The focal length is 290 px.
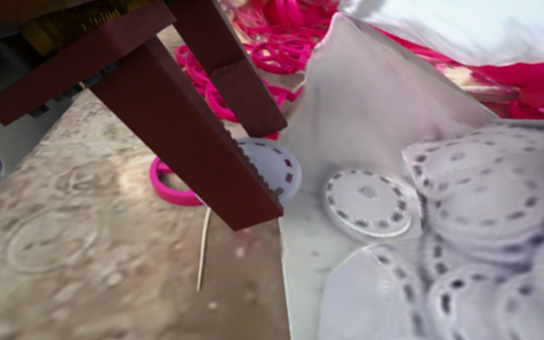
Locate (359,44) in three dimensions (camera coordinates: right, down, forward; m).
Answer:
(0.057, -0.082, 0.173)

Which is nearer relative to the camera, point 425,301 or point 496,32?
point 425,301

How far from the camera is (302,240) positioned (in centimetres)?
16.6

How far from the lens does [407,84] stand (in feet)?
0.607

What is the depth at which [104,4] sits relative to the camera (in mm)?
70

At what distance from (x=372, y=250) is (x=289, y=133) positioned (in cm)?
8.5

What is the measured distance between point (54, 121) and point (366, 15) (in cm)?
73.6

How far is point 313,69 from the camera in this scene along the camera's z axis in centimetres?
19.0

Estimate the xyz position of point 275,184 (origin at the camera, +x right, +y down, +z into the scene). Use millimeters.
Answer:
(2, 4, 134)

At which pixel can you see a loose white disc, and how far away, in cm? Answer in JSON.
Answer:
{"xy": [366, 198], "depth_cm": 17.4}

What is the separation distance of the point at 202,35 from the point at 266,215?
0.085 m

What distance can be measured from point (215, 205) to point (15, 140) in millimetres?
747

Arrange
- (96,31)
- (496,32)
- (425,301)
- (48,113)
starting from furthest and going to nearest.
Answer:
(48,113), (496,32), (425,301), (96,31)

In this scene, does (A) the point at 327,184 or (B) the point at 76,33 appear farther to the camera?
(A) the point at 327,184

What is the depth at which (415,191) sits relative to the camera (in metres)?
0.198

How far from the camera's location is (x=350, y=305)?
0.455 ft

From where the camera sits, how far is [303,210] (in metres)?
0.176

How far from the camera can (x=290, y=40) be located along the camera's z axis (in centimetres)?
34.4
